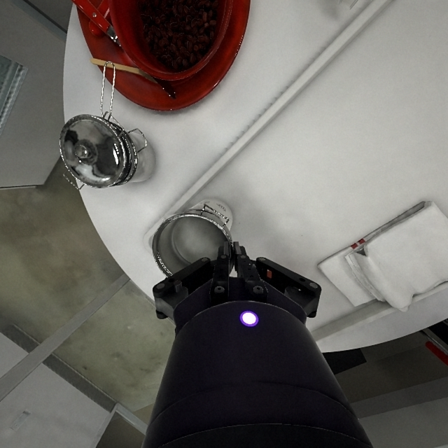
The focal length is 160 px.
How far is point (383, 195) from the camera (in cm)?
28.2
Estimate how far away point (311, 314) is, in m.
0.12
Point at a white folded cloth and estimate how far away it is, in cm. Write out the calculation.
Position in the image: (381, 259)
Edges: (374, 229), (413, 295)
Size in the image = √((413 − 374)² + (295 − 229)²) = 77 px
Physical size ≈ 14.4 cm
Depth = focal length × physical size / size in the image = 160 × 14.4 / 77 = 29.9 cm
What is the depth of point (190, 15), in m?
0.22
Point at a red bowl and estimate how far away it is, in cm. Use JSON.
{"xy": [127, 33], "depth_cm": 22.7}
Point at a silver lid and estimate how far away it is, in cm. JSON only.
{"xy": [93, 158], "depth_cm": 22.8}
